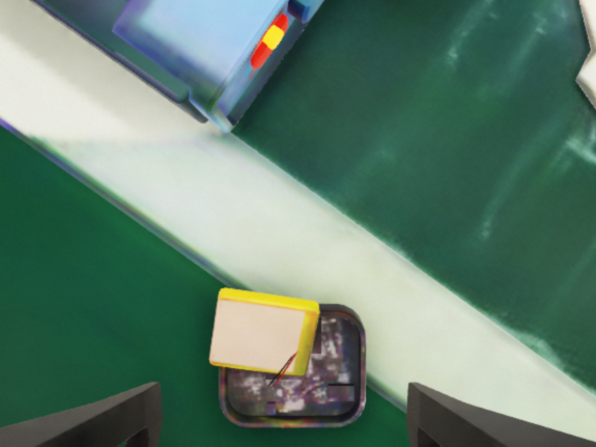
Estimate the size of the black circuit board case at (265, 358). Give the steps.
Actual span ≈ 5.3 cm
Endpoints: (209, 357), (365, 360)
Apparent span = √((365 − 209)² + (360 − 357)²) = 156 px
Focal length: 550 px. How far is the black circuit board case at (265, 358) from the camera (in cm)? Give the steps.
Distance from the camera = focal length × actual span / apparent span = 550 × 5.3 / 156 = 18.7 cm
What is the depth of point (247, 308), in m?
0.178
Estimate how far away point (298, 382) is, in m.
0.193
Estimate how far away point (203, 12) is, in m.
0.136
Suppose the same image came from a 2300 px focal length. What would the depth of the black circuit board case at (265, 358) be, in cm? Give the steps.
Distance from the camera = focal length × actual span / apparent span = 2300 × 5.3 / 156 = 78.1 cm
